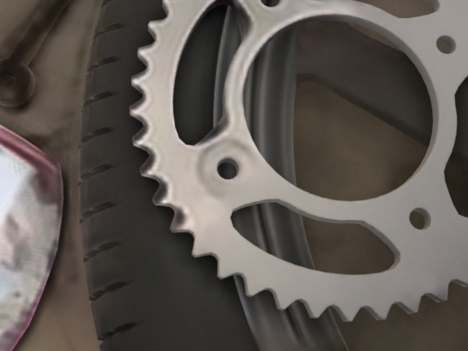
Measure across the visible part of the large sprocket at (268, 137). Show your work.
Real size ≈ 12.7 cm
Endpoints: (132, 137), (455, 137)
Size in pixels = 455 - 132 = 323 px
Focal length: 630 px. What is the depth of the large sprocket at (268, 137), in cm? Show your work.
Depth = focal length · real size / size in pixels = 630 · 12.7 / 323 = 24.8 cm
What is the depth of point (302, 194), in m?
0.239
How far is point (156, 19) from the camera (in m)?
0.264
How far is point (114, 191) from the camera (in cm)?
24.6
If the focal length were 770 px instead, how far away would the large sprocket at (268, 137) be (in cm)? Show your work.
Depth = focal length · real size / size in pixels = 770 · 12.7 / 323 = 30.3 cm
